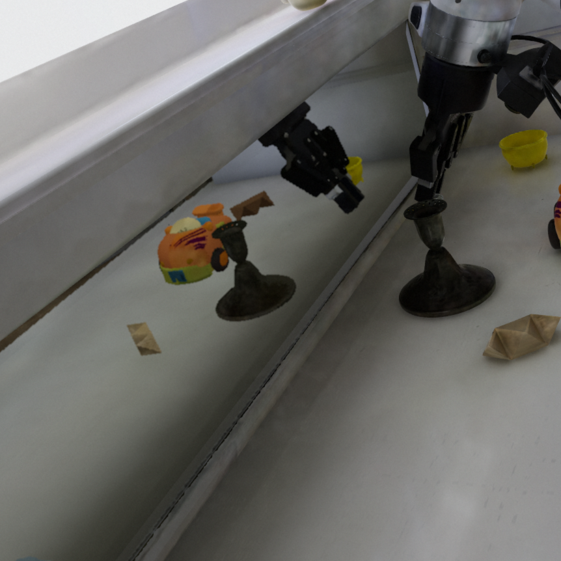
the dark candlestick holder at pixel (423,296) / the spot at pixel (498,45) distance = 26.0 centimetres
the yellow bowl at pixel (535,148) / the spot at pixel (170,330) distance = 58.0 centimetres
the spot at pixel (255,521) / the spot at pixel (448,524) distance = 14.0 centimetres
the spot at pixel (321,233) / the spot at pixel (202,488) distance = 30.3 centimetres
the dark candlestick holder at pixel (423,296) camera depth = 73.5 centimetres
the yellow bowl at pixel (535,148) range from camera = 94.5 centimetres
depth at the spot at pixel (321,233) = 78.2 centimetres
